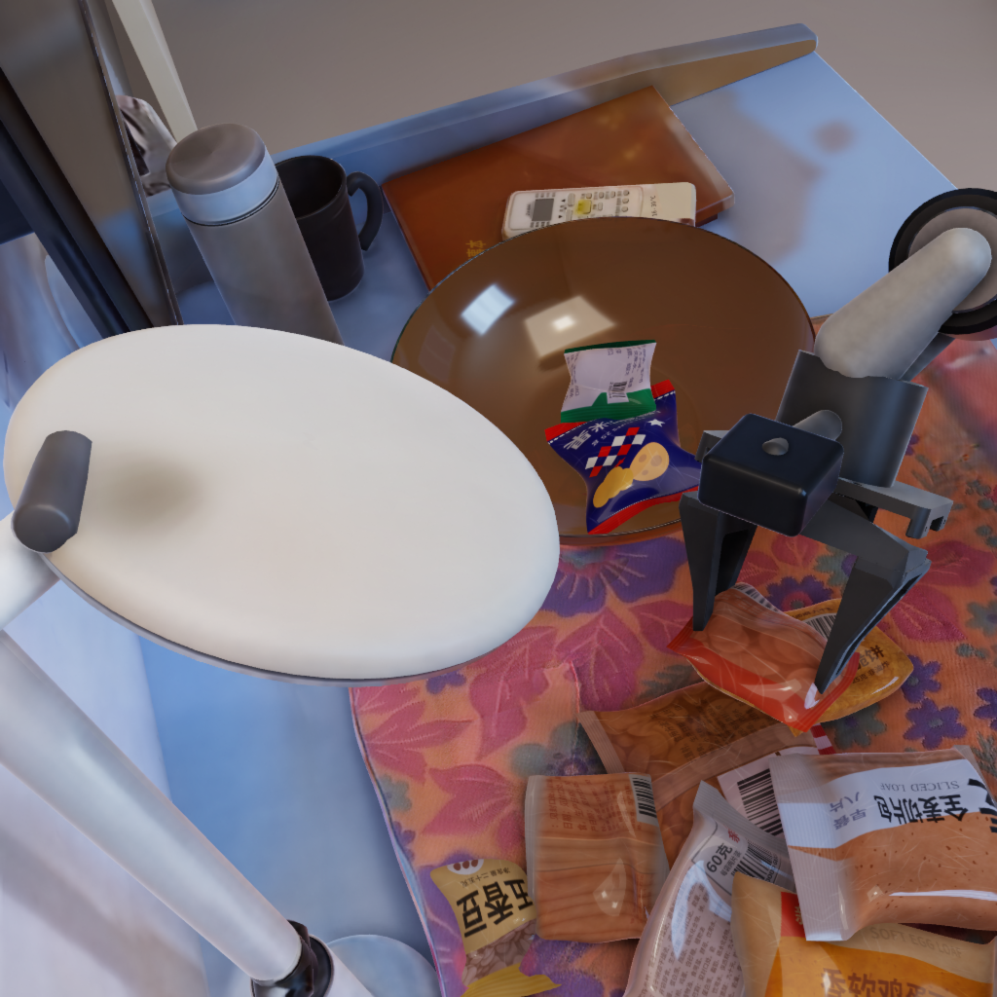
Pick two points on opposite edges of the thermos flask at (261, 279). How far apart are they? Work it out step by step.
Actual size: about 6.9 cm
Edges: (221, 296), (311, 260)
Size in pixels = sqrt((311 - 221)^2 + (296 - 260)^2) = 97 px
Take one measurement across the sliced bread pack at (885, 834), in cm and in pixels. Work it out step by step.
Actual size: about 8.6 cm
Edges: (880, 752), (891, 922)
Size in pixels = sqrt((891 - 880)^2 + (922 - 752)^2) = 170 px
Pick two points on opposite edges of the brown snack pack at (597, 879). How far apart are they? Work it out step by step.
Actual size: about 8.6 cm
Edges: (594, 775), (600, 942)
Size in pixels = sqrt((600 - 594)^2 + (942 - 775)^2) = 167 px
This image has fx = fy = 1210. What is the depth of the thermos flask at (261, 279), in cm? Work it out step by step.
Distance from the camera = focal length * actual size / size in pixels = 1210 * 6.9 / 97 = 86.1 cm
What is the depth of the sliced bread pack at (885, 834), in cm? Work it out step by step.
Distance from the camera = focal length * actual size / size in pixels = 1210 * 8.6 / 170 = 61.2 cm
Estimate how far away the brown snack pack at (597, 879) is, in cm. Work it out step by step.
Distance from the camera = focal length * actual size / size in pixels = 1210 * 8.6 / 167 = 62.3 cm
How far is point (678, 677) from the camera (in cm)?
73.3
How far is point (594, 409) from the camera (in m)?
0.839
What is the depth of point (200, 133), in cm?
82.1
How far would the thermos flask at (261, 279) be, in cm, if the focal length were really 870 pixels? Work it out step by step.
Distance from the camera = focal length * actual size / size in pixels = 870 * 6.9 / 97 = 61.9 cm
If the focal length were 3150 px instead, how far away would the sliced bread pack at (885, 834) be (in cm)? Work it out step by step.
Distance from the camera = focal length * actual size / size in pixels = 3150 * 8.6 / 170 = 159.4 cm
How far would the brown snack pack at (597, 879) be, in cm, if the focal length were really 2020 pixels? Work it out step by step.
Distance from the camera = focal length * actual size / size in pixels = 2020 * 8.6 / 167 = 104.0 cm
